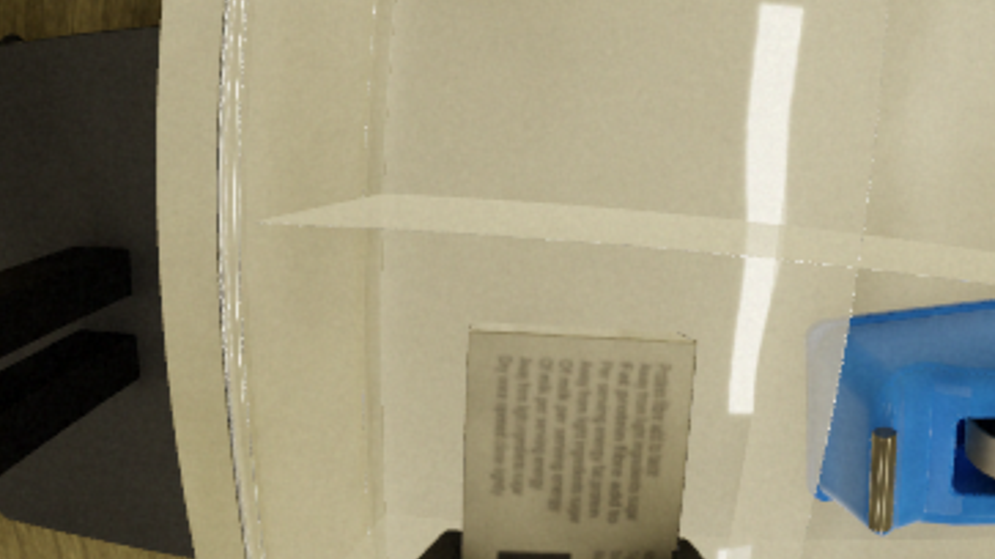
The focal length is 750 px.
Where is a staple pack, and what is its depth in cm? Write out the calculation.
Pixel: (533, 532)
Edge pixels: (463, 503), (682, 512)
Size in the image = √((682 − 463)² + (512 − 503)²) = 219 px
Actual size ≈ 3.0 cm
Distance from the camera = focal length × actual size / size in the image = 750 × 3.0 / 219 = 10.3 cm
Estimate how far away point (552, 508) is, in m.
0.099
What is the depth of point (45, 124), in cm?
63.1
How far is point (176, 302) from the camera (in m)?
0.191
